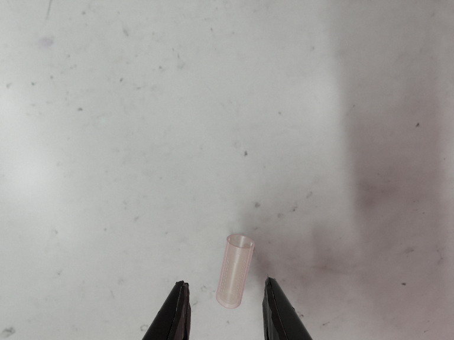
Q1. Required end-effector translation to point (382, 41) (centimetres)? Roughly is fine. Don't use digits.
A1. right by eight centimetres / up by eight centimetres / forward by nine centimetres

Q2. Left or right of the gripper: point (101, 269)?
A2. left

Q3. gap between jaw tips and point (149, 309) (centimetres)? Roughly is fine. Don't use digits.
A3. eight centimetres

